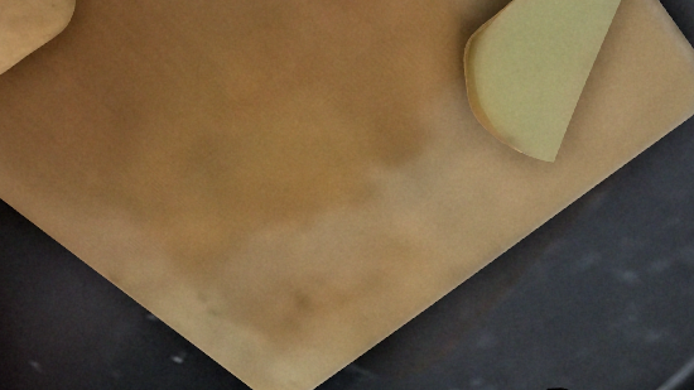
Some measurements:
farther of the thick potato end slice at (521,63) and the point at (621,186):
The point at (621,186)
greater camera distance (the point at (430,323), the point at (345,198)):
The point at (430,323)
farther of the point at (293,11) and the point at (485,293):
The point at (485,293)
